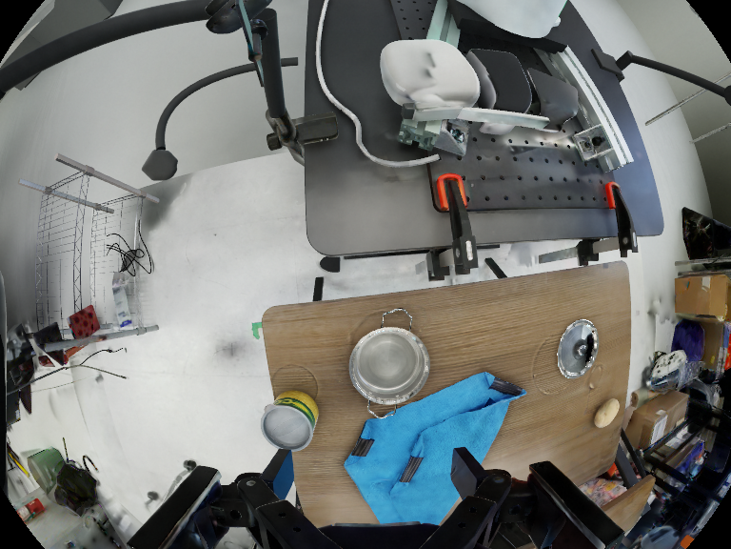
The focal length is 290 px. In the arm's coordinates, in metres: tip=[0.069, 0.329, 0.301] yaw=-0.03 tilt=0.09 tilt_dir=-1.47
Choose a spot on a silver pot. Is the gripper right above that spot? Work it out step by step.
Silver pot: pixel (399, 371)
Spot straight below the gripper: (367, 360)
Gap right in the picture ≈ 0.042 m
Gap up in the picture ≈ -0.016 m
Picture right, in the arm's axes = (cos(yaw), sin(yaw)) = (cos(-0.03), sin(-0.03)) = (1.000, -0.030)
Picture up, in the arm's axes = (-sin(yaw), cos(yaw)) = (0.030, 1.000)
Move = gap right * picture right + gap up * picture up = 0.042 * (1.000, -0.030) + (-0.016) * (0.030, 1.000) = (0.042, -0.017) m
New position = tip + move = (0.069, 0.329) + (0.042, -0.017) = (0.111, 0.312) m
Distance to move = sqrt(0.042^2 + (-0.017)^2) = 0.045 m
Lined up (within 0.02 m)? 0.045 >= 0.02, so no
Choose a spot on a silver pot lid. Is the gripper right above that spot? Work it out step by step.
Silver pot lid: pixel (577, 351)
Spot straight below the gripper: (367, 360)
Gap right in the picture ≈ 0.337 m
Gap up in the picture ≈ -0.012 m (measured parallel to the ground, though from here the point appears above the landing spot)
Picture right, in the arm's axes = (cos(yaw), sin(yaw)) = (cos(-0.03), sin(-0.03)) = (1.000, -0.030)
Picture up, in the arm's axes = (-sin(yaw), cos(yaw)) = (0.030, 1.000)
Move = gap right * picture right + gap up * picture up = 0.337 * (1.000, -0.030) + (-0.012) * (0.030, 1.000) = (0.337, -0.022) m
New position = tip + move = (0.069, 0.329) + (0.337, -0.022) = (0.406, 0.307) m
Distance to move = sqrt(0.337^2 + (-0.022)^2) = 0.338 m
Lined up (within 0.02 m)? 0.338 >= 0.02, so no
